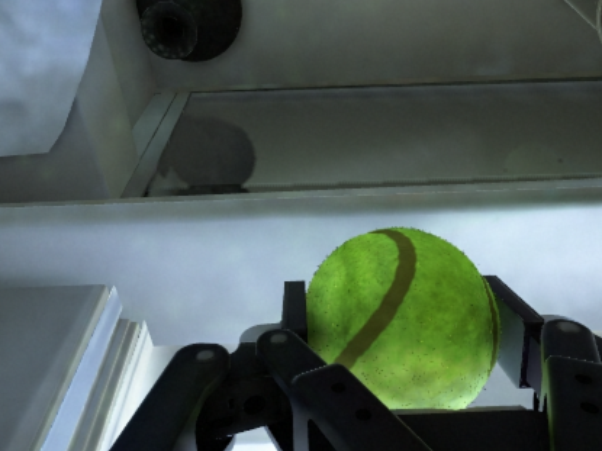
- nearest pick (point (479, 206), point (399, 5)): point (479, 206)
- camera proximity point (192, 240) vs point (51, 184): point (192, 240)
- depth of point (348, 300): 128 mm
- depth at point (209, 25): 400 mm
